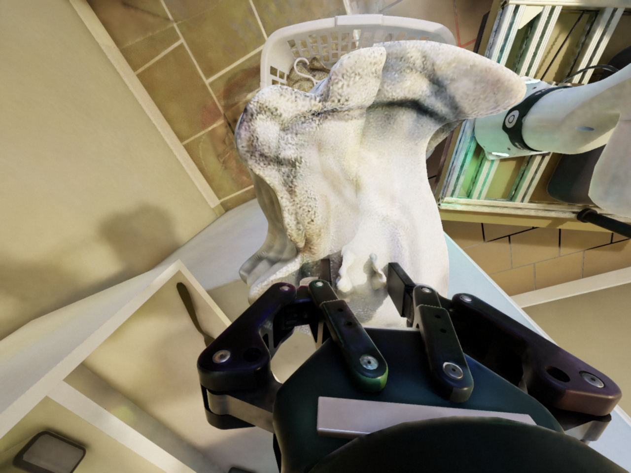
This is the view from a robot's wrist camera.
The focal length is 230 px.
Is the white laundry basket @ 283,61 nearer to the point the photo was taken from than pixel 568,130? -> nope
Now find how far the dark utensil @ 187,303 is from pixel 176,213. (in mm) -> They're about 661 mm apart.
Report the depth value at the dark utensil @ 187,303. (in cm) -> About 37.8 cm.
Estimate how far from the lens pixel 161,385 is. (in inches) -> Roughly 19.9 in from the viewpoint.
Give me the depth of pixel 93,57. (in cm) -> Roughly 80.6 cm.
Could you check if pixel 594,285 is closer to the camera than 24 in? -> nope
